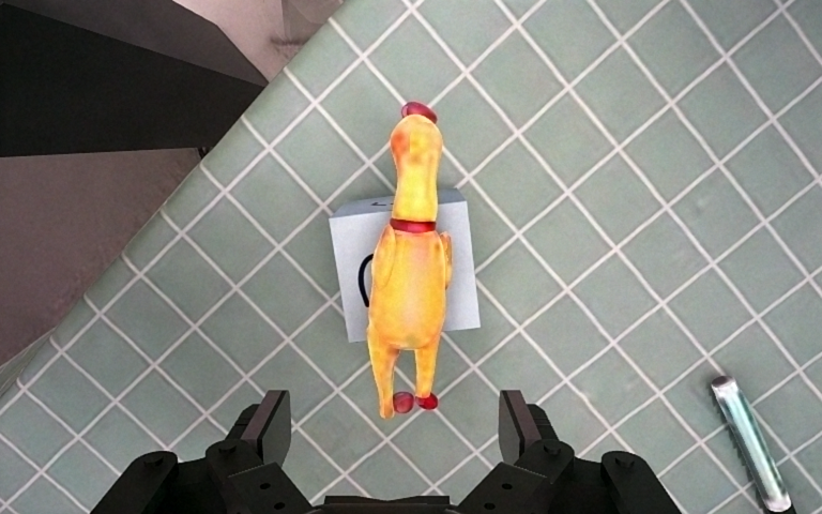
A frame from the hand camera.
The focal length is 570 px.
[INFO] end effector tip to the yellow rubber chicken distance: 64 millimeters
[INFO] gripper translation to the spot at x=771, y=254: right: 229 millimeters / up: 28 millimeters / forward: 154 millimeters
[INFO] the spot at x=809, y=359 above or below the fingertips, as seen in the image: above
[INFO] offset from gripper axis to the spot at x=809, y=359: right: 263 millimeters / down: 41 millimeters
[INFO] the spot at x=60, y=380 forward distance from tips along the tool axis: 160 millimeters
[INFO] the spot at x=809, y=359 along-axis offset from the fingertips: 154 millimeters
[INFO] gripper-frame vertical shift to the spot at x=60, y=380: down: 59 millimeters
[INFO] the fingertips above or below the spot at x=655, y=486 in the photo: above
